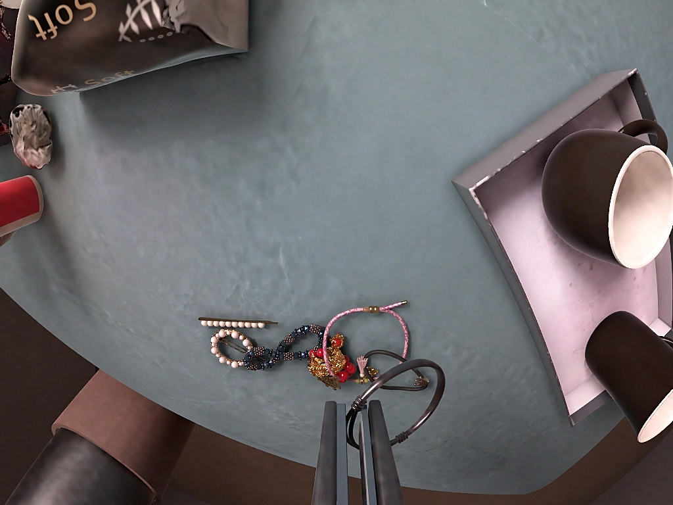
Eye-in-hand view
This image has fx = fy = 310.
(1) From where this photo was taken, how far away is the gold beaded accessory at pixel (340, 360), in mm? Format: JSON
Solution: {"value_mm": 230}
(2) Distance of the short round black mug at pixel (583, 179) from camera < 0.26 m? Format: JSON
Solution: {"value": true}
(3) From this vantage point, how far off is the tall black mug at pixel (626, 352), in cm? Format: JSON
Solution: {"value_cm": 17.8}
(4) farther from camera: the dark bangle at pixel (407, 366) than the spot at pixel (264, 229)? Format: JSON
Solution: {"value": false}
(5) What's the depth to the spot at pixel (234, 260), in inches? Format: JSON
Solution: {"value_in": 8.6}
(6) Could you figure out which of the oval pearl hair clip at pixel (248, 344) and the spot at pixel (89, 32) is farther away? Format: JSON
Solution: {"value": "oval pearl hair clip at pixel (248, 344)"}
